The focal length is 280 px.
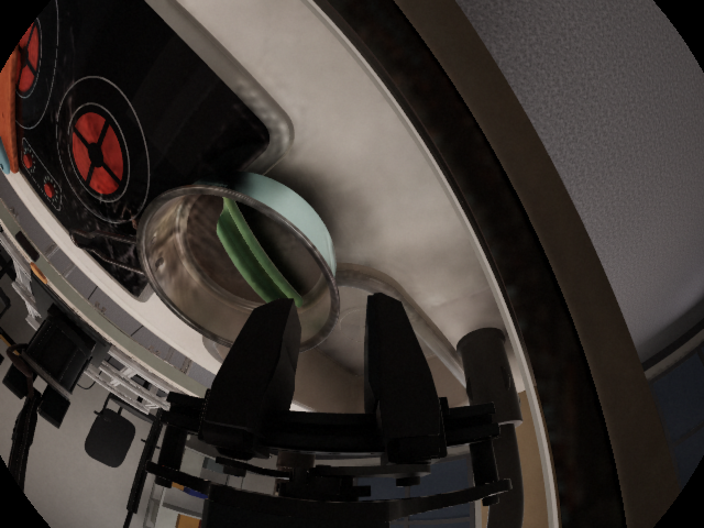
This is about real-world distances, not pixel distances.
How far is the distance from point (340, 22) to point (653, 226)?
4.992 feet

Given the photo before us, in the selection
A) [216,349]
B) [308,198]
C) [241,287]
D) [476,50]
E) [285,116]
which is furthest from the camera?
[216,349]

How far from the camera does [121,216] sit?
12.3cm

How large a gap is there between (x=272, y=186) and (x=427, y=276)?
9.0cm

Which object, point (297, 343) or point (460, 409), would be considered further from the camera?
point (297, 343)

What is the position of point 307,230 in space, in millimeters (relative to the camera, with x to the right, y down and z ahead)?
(-16, -12, 98)

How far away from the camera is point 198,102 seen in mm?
85

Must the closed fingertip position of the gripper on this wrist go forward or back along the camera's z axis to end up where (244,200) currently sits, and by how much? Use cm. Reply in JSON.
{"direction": "back", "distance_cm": 1.8}

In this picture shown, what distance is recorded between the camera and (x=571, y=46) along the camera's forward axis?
16.29 inches

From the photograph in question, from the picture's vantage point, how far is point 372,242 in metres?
0.13

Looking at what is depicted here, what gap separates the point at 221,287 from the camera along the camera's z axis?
0.494 feet

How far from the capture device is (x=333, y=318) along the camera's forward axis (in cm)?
11.2

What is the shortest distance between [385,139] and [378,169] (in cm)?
1.3

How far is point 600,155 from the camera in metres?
0.60

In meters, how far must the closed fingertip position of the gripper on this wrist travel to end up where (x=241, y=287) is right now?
0.07

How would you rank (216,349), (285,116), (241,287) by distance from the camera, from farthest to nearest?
(216,349) > (241,287) > (285,116)

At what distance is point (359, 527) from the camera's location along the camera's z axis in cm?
2.5

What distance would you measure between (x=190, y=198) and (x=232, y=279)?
0.05 m

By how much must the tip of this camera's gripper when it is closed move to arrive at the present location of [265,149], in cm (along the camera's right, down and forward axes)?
(-2.6, -6.5, 0.0)

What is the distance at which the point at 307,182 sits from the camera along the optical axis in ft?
0.37

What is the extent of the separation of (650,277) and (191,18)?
1.92 metres

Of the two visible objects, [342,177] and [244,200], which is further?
[342,177]

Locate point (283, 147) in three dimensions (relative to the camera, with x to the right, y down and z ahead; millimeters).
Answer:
(-27, -45, 99)

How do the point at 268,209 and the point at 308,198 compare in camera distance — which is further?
the point at 308,198

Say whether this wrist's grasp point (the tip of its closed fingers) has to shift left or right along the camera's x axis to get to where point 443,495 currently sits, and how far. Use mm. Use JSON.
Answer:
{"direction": "right", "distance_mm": 27}

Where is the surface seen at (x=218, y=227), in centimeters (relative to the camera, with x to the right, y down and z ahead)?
(-5.7, -1.6, 10.8)

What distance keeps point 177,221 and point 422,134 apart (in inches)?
4.79
